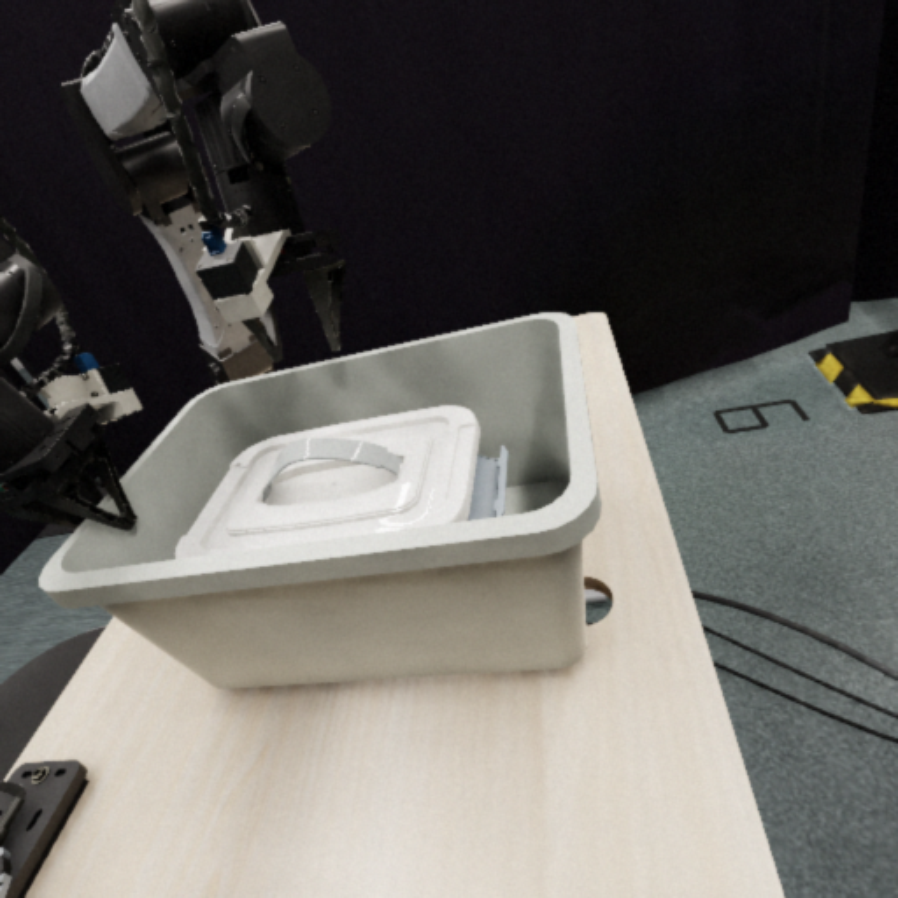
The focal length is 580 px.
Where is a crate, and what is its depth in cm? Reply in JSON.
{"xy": [349, 627], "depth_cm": 41.4}
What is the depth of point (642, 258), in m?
1.515
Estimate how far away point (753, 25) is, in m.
1.256
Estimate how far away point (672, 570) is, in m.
0.478
